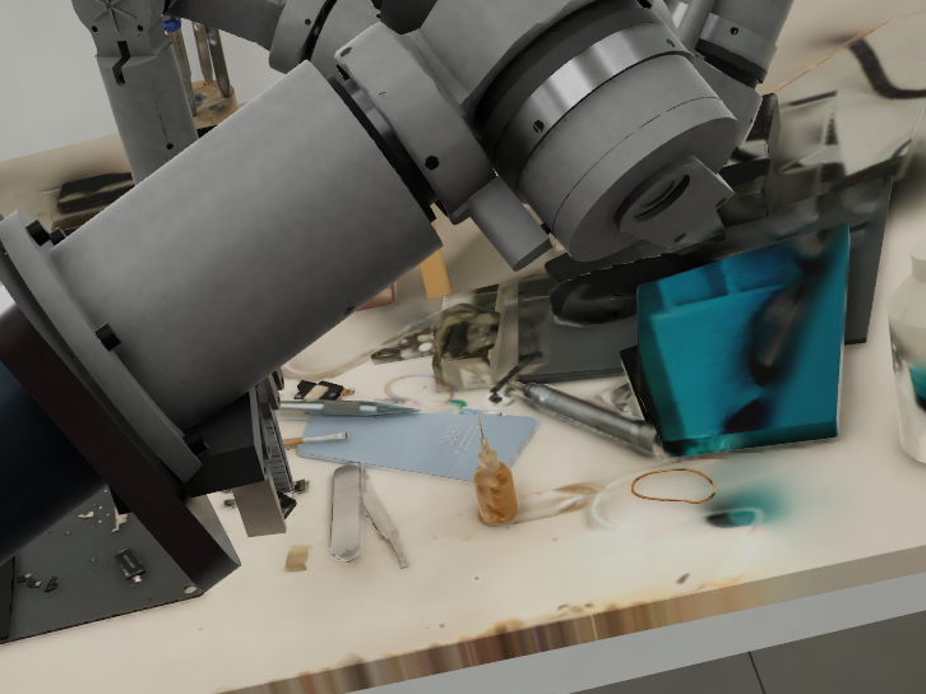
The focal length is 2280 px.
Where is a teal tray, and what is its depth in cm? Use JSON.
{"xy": [763, 327], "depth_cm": 145.4}
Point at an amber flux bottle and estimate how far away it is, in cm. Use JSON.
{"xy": [503, 499], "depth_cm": 136.9}
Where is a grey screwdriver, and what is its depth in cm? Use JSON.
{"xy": [642, 435], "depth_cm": 140.3}
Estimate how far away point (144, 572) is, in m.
1.41
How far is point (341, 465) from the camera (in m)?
1.47
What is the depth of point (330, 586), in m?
1.37
